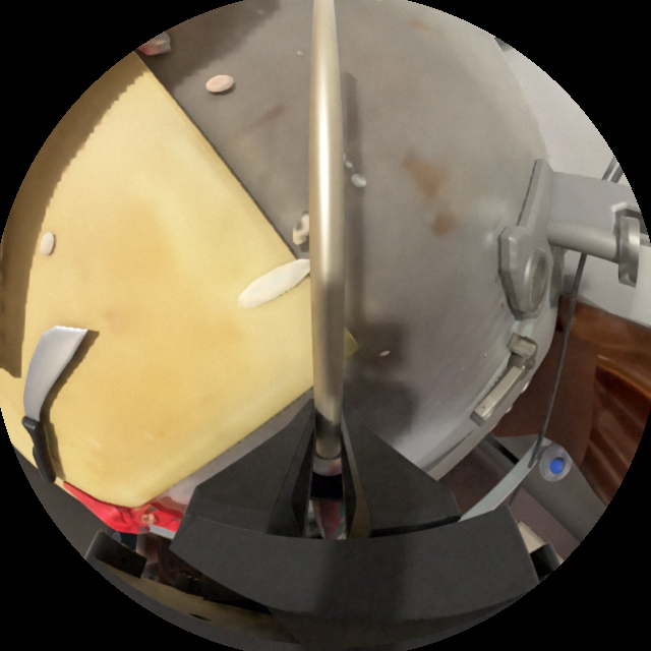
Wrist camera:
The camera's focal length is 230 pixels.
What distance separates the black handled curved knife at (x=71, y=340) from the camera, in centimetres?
8.4

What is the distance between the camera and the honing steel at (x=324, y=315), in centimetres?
7.9

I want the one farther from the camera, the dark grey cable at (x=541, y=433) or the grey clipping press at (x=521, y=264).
dark grey cable

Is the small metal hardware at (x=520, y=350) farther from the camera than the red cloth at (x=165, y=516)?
yes

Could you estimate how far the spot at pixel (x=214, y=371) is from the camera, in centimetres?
13.9

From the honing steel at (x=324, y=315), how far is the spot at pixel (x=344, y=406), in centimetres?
4.2

